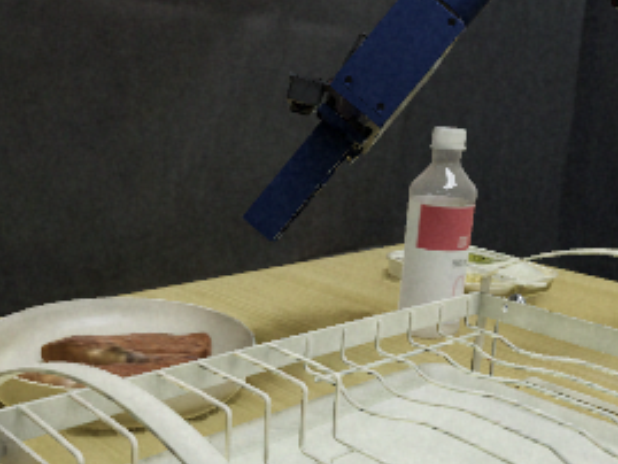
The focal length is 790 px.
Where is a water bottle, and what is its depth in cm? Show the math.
Position in the image: (442, 244)
Opposite edges: (406, 227), (470, 233)
Span in pixels = sqrt((470 - 406)**2 + (233 - 227)**2) = 64 px
Physical span ~ 5.9 cm
Distance from the camera = focal length * physical span / span in pixels = 790 * 5.9 / 64 = 72.8 cm
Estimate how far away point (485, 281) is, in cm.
61.4
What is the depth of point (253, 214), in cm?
54.8
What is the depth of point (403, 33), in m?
0.50
